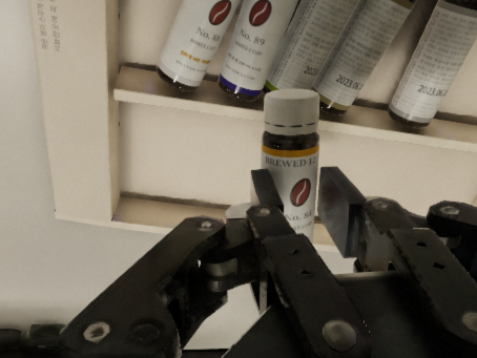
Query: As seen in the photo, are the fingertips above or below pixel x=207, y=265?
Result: The fingertips appear above pixel x=207, y=265 in the photo.
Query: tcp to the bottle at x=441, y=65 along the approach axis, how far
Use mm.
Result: Close to 50 millimeters.
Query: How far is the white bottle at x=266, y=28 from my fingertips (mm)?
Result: Estimated at 77 millimeters.
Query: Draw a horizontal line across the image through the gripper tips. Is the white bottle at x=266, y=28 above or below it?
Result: The white bottle at x=266, y=28 appears above the gripper tips in the image.
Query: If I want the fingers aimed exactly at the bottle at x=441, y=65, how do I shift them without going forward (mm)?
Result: 81 millimeters right and 42 millimeters up.
